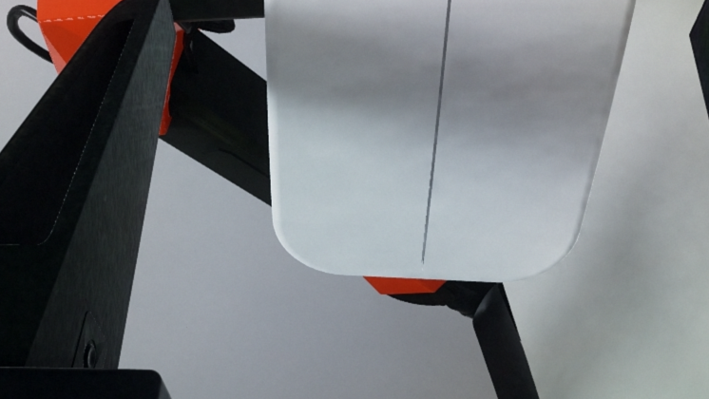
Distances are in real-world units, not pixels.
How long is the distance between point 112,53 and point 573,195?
3.14 inches

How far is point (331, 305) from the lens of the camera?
1017 millimetres

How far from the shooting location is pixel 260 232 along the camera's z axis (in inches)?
37.12

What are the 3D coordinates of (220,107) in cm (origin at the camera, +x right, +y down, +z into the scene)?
(-8.2, -5.7, 45.8)

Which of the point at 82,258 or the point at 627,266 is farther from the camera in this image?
the point at 627,266

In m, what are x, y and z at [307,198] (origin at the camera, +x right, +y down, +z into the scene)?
(-0.008, 0.000, 0.133)

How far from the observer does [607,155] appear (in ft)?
1.603

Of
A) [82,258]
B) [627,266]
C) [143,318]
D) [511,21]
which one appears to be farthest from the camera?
[143,318]

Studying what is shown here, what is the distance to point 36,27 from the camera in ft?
2.562

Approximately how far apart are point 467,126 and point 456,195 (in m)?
0.014

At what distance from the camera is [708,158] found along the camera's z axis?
0.396 m

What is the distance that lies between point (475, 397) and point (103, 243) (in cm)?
111.0

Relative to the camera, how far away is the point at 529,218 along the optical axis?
13.4 centimetres

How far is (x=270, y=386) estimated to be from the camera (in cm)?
110.2

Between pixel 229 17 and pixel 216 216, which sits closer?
pixel 229 17

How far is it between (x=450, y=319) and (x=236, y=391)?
1.113ft

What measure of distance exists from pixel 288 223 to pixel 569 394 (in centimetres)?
36.2

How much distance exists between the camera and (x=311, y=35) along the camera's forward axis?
116 mm

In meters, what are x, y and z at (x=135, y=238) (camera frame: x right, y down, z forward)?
(-0.030, 0.005, 0.101)

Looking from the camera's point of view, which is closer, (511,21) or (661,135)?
(511,21)

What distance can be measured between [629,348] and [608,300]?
0.038m

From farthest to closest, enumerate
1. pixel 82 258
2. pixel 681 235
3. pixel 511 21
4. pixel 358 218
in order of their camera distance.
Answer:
pixel 681 235, pixel 358 218, pixel 511 21, pixel 82 258

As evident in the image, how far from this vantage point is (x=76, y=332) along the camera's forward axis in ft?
0.263
